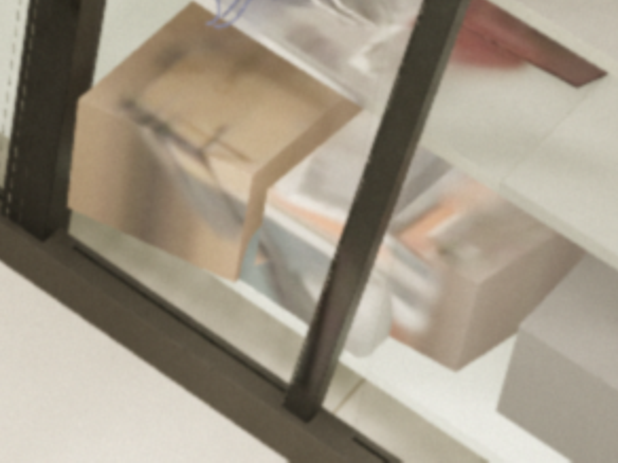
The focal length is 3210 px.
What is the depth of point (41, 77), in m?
3.29
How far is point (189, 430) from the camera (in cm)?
338.7
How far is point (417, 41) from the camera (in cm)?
286.3
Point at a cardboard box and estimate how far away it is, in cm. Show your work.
Position in the image: (142, 157)
Opposite edges: (74, 142), (198, 198)
Span in pixels = √((198 - 74)² + (198 - 142)²) = 136 px
Actual span ≈ 14.3 cm
Distance = focal length × actual span / span in pixels = 3210 × 14.3 / 136 = 337.5 cm
